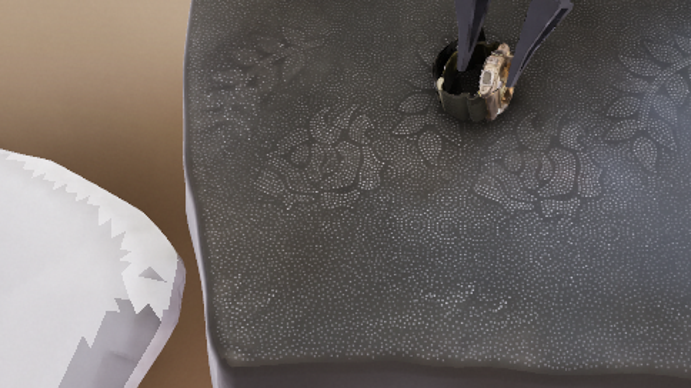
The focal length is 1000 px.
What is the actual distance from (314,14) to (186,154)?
7.19 inches

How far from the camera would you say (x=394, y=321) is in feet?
2.328

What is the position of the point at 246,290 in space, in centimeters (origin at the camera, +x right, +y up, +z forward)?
(-7.3, -7.1, 72.5)

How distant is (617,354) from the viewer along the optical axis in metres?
0.692

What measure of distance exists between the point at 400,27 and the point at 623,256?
286 millimetres

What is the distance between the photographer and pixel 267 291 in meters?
0.724

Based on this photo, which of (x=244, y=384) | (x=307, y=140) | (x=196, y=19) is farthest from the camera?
(x=196, y=19)

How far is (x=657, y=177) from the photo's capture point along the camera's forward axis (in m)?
0.772

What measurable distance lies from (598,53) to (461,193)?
0.625 feet

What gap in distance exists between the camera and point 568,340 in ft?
2.286

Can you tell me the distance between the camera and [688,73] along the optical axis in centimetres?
83.5

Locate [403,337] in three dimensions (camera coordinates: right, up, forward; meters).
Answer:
(0.041, -0.102, 0.704)

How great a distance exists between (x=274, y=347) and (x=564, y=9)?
0.338m

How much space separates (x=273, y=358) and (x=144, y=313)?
277mm

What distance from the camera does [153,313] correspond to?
0.942 m

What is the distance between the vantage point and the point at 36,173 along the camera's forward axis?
1.070 meters

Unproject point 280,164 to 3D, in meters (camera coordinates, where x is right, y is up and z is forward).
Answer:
(-0.052, 0.023, 0.791)

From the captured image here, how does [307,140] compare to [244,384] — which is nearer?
[244,384]

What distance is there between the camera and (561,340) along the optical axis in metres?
0.697

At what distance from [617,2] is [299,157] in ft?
1.058

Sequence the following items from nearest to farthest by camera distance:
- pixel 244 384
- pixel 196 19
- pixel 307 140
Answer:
pixel 244 384 → pixel 307 140 → pixel 196 19

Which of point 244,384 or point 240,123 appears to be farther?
point 240,123
